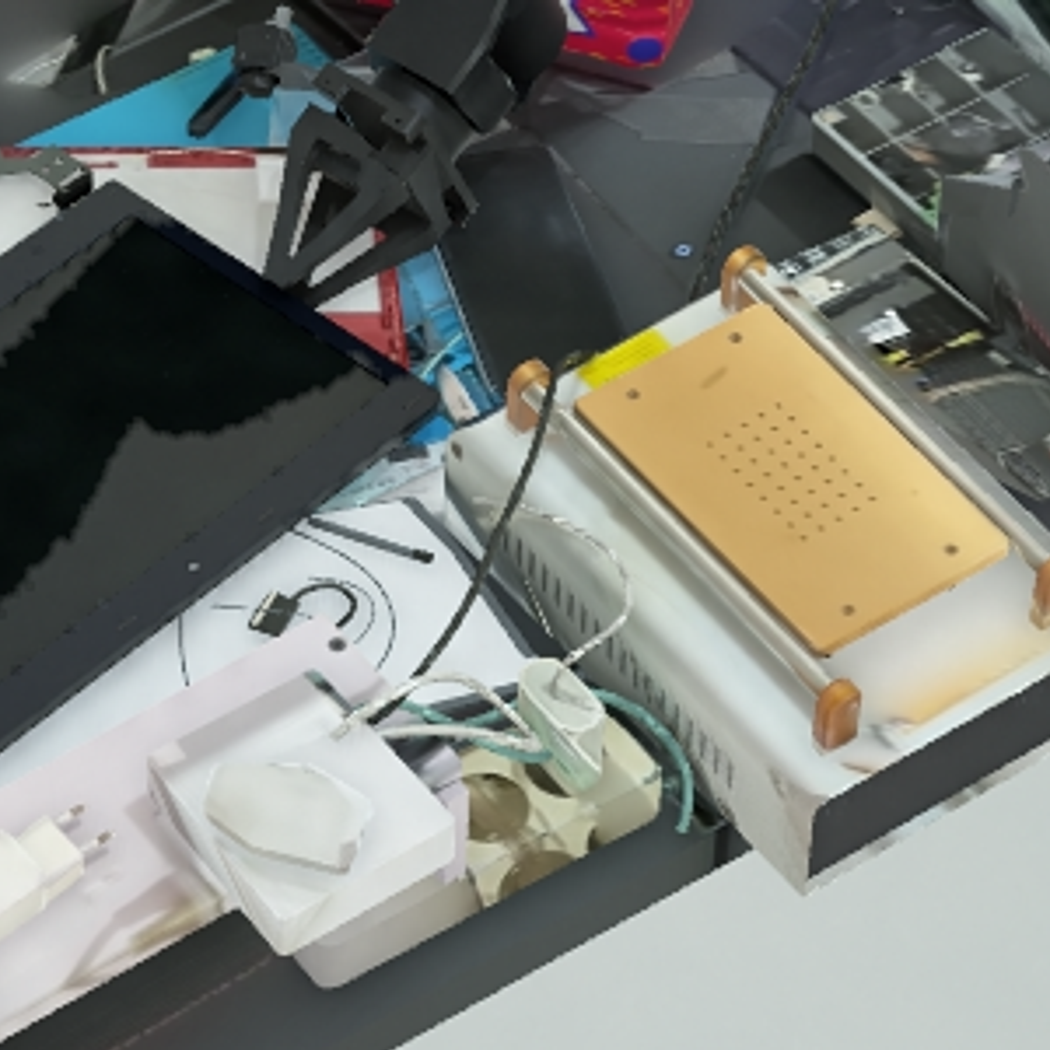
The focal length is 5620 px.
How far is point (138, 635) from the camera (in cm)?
261.5
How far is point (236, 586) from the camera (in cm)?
265.6
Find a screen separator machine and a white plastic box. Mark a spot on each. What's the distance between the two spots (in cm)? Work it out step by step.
Screen separator machine: at (918, 677), depth ≈ 255.1 cm
White plastic box: at (292, 901), depth ≈ 239.9 cm
Gap in the image plane ≈ 29.9 cm
Depth gap = 255.1 − 239.9 = 15.2 cm
Distance = √(gap in the image plane² + depth gap²) = √(29.9² + 15.2²) = 33.5 cm
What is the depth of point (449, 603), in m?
2.656
